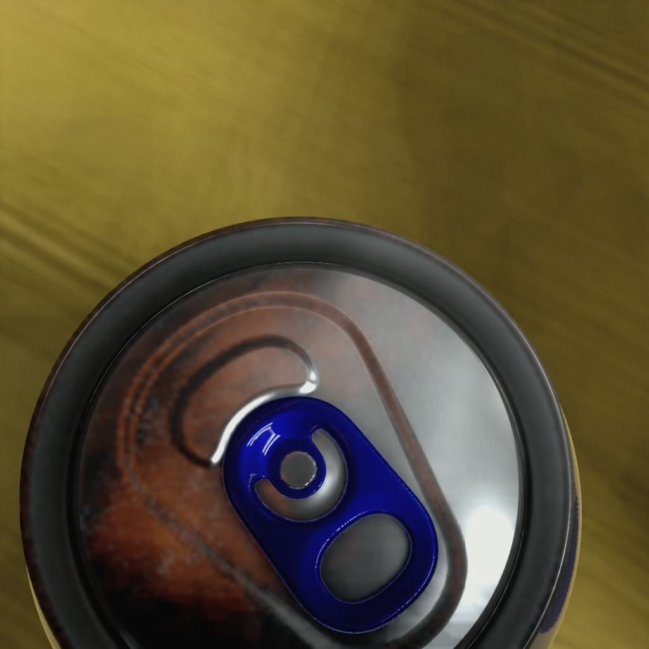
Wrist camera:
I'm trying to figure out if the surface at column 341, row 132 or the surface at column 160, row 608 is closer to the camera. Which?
The surface at column 160, row 608.

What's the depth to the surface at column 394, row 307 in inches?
Approximately 3.2 inches.

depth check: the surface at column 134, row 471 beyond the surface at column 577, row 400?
No.

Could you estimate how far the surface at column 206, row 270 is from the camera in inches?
Approximately 3.3 inches.

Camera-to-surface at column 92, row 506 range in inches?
Approximately 3.0 inches.

